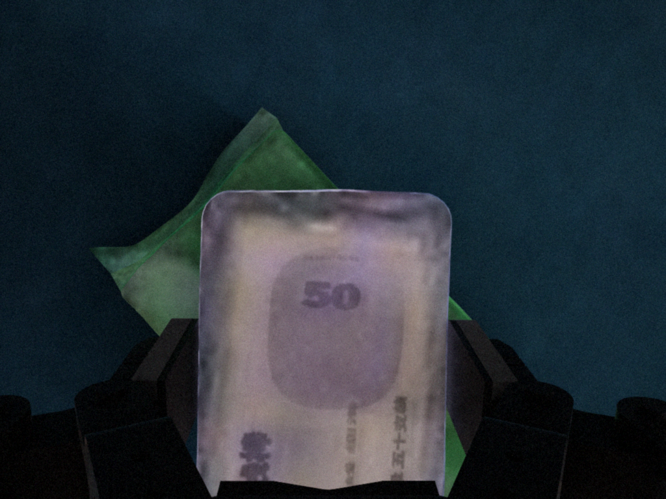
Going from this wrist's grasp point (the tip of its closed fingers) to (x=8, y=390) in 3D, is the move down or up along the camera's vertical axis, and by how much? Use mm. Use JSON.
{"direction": "down", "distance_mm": 22}

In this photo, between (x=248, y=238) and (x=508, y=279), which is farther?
(x=508, y=279)

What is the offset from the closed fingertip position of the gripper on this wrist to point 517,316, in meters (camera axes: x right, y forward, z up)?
(0.068, 0.062, 0.004)

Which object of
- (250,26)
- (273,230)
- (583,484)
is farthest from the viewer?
(250,26)

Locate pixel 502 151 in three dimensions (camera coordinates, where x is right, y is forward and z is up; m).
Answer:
(0.059, 0.214, 0.034)

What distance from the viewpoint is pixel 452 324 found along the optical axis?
0.482ft

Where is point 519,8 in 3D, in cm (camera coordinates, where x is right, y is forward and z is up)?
(6.5, 21.3, 8.4)

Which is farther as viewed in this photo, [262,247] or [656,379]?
[656,379]

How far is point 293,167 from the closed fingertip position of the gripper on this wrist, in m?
0.055

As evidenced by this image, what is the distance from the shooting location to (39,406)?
21.4 centimetres

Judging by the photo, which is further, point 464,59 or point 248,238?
point 464,59

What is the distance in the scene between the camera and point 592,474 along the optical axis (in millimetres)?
105

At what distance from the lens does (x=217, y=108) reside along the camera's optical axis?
21.2 cm

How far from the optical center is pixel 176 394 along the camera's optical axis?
0.413 ft

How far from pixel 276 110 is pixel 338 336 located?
100 millimetres

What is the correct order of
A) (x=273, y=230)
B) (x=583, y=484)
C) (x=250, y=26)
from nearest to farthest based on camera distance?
(x=583, y=484) < (x=273, y=230) < (x=250, y=26)

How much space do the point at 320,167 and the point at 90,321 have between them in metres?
0.097

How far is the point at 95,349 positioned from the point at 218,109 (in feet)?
0.308

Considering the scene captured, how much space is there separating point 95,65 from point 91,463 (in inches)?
6.57

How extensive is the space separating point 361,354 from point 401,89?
0.353 feet

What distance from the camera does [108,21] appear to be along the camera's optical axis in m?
0.210

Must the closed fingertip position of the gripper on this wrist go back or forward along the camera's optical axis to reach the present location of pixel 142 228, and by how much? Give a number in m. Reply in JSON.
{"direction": "forward", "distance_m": 0.059}

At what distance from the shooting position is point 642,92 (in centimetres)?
21.5

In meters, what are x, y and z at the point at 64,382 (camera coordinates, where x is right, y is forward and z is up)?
(-0.094, 0.214, -0.047)

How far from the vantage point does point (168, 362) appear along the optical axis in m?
0.124

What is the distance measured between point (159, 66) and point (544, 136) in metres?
0.137

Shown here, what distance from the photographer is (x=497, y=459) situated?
0.082m
